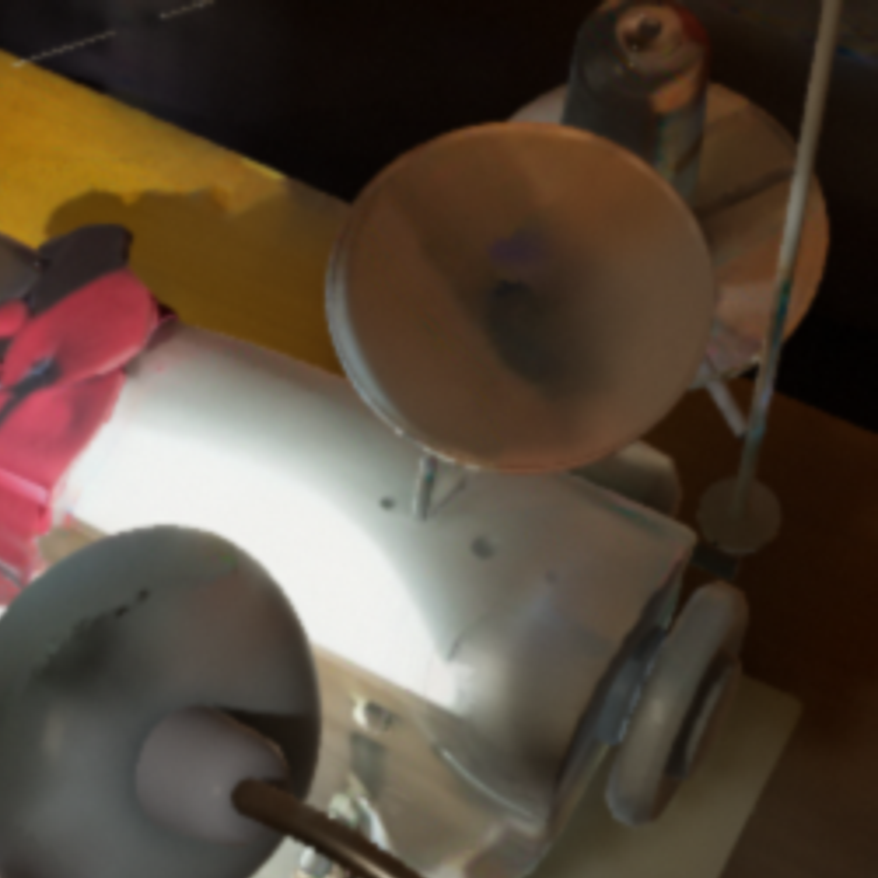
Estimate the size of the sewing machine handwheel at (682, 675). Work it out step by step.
Physical size ≈ 7.8 cm
Edges: (612, 816), (728, 584)
Size in the image = √((728 - 612)² + (816 - 584)²) = 259 px
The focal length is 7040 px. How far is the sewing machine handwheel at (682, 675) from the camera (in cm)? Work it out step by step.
Distance from the camera = focal length × physical size / size in the image = 7040 × 7.8 / 259 = 212.0 cm
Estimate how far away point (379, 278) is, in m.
2.092
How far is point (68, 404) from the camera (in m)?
2.117
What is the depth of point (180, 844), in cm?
201.9
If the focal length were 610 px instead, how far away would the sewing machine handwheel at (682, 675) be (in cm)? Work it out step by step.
Distance from the camera = focal length × physical size / size in the image = 610 × 7.8 / 259 = 18.4 cm
